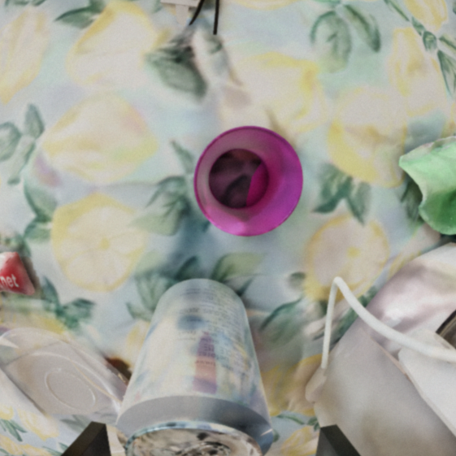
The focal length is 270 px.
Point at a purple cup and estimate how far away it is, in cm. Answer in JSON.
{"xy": [276, 166], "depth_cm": 15.0}
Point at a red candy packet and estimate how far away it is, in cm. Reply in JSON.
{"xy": [0, 267], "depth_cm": 17.2}
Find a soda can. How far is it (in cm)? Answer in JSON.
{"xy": [188, 418], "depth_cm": 7.9}
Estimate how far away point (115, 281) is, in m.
0.19
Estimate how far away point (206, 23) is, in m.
0.14
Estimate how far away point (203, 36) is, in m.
0.14
